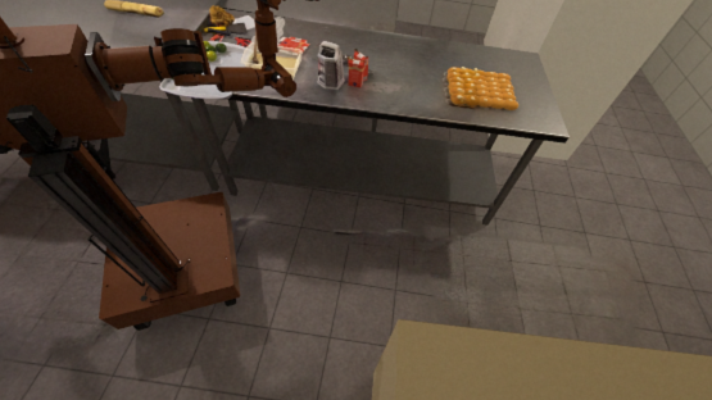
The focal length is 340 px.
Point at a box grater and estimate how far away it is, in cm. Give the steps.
Position in the image: (331, 63)
Endpoints: (330, 89), (332, 43)
Apparent size = √((332 - 330)² + (89 - 43)²) = 46 px
Physical size ≈ 20.7 cm
Distance from the camera = focal length · physical size / apparent size = 340 · 20.7 / 46 = 153.0 cm
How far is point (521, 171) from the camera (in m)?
2.005
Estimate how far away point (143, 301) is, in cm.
160.9
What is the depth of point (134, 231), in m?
1.328
